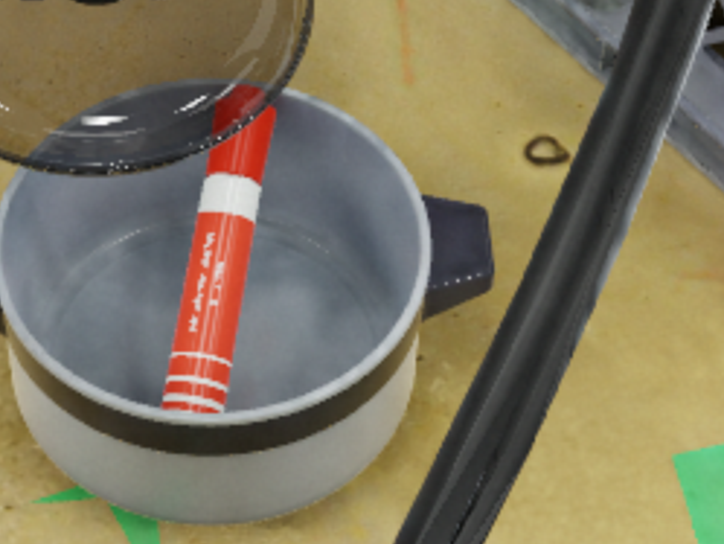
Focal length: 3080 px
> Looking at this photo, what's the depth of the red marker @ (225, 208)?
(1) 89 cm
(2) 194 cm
1
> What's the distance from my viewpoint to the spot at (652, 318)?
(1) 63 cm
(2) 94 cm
2
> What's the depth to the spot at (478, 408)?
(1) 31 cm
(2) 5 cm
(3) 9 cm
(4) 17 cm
1
